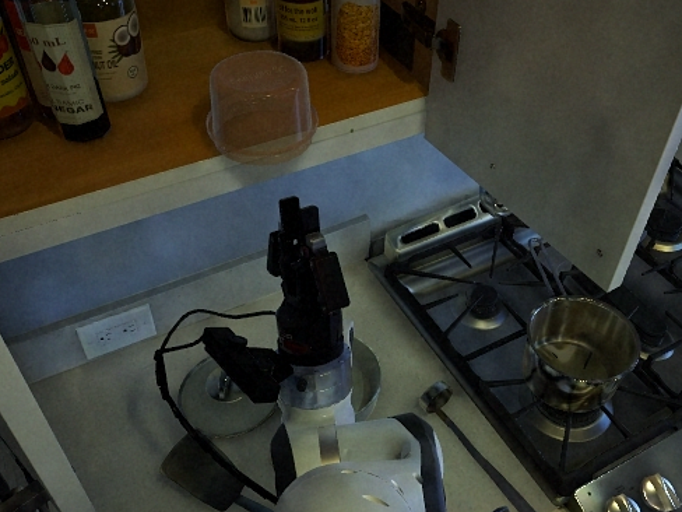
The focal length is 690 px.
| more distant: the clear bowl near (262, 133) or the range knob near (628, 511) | The range knob. |
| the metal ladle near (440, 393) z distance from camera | 115 cm. |
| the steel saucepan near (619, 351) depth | 112 cm. |
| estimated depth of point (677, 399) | 114 cm. |
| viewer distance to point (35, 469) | 43 cm. |
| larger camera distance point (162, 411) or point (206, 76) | Point (162, 411). |
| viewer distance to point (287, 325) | 74 cm. |
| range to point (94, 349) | 119 cm. |
